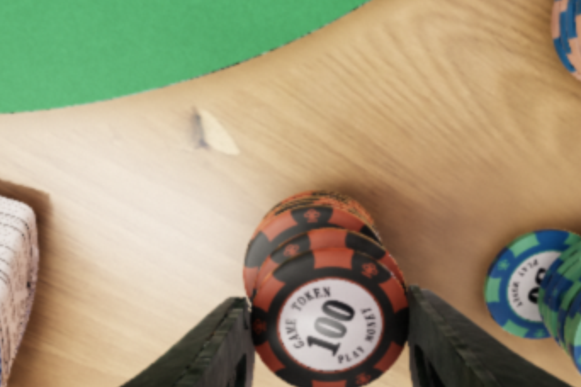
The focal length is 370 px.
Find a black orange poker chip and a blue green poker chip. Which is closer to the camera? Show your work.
Black orange poker chip: at (323, 325), depth ≈ 9.2 cm
Blue green poker chip: at (518, 316), depth ≈ 12.6 cm
Compare the depths: 9.2 < 12.6
Answer: black orange poker chip
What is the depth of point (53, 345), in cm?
12.8
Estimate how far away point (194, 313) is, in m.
0.126
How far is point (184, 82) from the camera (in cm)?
10.7
